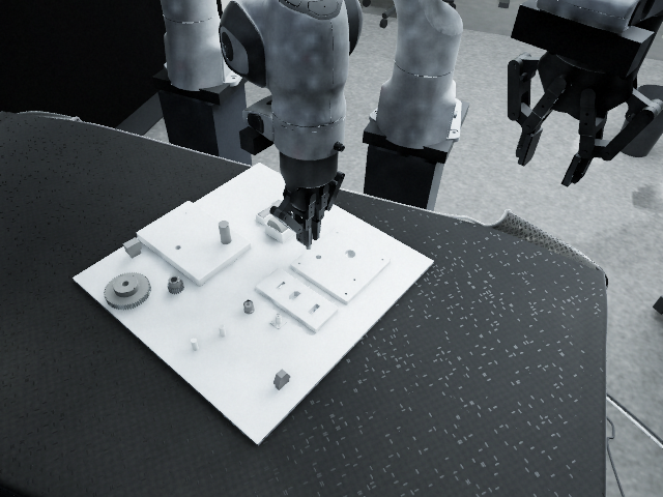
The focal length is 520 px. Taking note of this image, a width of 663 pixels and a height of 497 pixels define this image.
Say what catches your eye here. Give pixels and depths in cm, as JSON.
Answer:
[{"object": "grey disc", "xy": [120, 288], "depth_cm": 71.8}, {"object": "white board", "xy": [323, 296], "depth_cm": 74.6}]

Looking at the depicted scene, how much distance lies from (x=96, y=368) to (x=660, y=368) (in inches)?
65.07

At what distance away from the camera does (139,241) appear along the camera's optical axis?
77.6cm

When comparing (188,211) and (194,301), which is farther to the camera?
(188,211)

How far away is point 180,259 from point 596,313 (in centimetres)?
61.3

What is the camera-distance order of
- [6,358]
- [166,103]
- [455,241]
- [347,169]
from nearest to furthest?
[6,358]
[455,241]
[166,103]
[347,169]

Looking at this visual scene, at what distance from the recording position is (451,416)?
2.061ft

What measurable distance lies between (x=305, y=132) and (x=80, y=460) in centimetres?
44.5

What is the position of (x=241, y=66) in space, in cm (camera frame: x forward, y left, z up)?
(58.4, 10.1, 20.6)

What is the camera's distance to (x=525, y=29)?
15.41 inches

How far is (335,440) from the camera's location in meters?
0.603

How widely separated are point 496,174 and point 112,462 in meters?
2.056

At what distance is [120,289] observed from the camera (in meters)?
0.717

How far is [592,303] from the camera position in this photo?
75.8 centimetres

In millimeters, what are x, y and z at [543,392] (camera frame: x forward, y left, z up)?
(655, -269, -184)

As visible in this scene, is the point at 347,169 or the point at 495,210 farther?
the point at 347,169

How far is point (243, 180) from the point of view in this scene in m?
0.928

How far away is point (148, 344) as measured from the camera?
68.0cm
